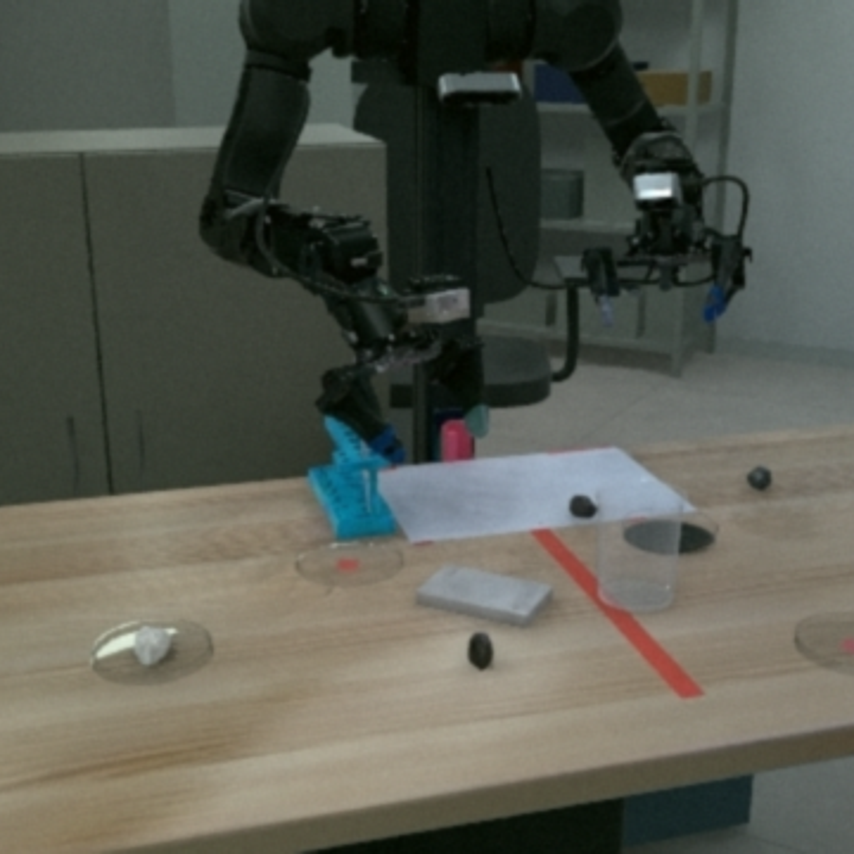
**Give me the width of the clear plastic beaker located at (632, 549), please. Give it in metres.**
0.06 m

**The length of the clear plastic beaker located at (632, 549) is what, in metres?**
0.11 m

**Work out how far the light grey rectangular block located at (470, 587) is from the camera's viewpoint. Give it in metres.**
1.04 m

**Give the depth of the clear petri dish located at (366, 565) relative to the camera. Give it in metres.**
1.11 m

